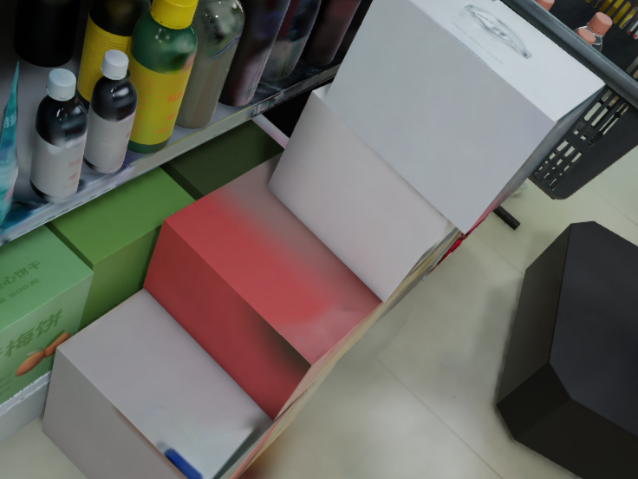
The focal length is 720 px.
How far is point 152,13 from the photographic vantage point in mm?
836

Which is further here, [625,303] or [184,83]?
[625,303]

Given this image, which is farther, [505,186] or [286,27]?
[286,27]

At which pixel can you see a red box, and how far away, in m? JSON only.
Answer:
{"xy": [244, 305], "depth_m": 1.047}

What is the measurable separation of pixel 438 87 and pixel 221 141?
1.719 feet

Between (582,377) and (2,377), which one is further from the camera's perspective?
(582,377)

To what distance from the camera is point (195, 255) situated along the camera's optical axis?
1.065 meters

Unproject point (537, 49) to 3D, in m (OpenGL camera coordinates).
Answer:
(0.278, 0.240, -0.919)

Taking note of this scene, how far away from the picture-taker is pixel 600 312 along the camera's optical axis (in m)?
1.685

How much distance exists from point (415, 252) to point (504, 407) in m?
0.761

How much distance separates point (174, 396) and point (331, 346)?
10.24 inches

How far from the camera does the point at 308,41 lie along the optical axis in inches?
47.72

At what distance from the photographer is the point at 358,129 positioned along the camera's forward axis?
101.7 centimetres

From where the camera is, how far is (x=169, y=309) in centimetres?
117.9

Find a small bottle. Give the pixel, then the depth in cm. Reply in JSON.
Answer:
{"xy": [119, 107], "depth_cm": 84.6}

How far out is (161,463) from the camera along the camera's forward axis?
105.7cm

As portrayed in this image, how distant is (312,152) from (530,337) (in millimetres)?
866

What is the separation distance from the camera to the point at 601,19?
3.519 feet

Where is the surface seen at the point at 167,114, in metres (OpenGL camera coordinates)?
(-0.194, 0.161, -0.927)

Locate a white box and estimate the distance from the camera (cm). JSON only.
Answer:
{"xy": [425, 62], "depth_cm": 90.4}
